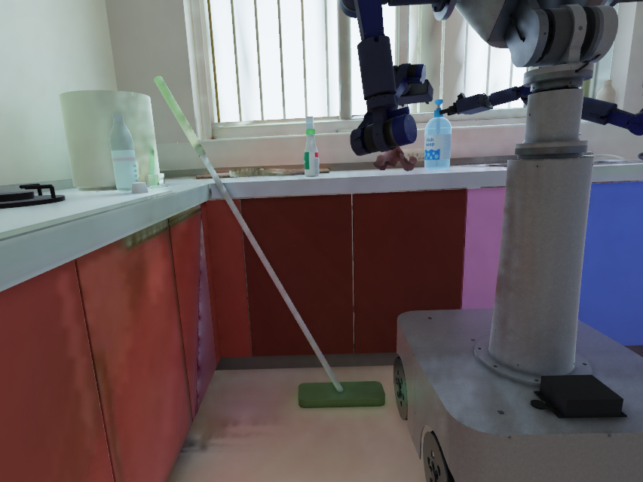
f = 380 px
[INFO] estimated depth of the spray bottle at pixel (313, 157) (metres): 1.41
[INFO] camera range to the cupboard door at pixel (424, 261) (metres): 1.41
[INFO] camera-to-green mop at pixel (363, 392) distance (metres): 1.33
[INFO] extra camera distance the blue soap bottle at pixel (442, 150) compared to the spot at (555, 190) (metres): 0.73
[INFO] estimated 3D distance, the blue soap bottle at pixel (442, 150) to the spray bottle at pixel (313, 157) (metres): 0.53
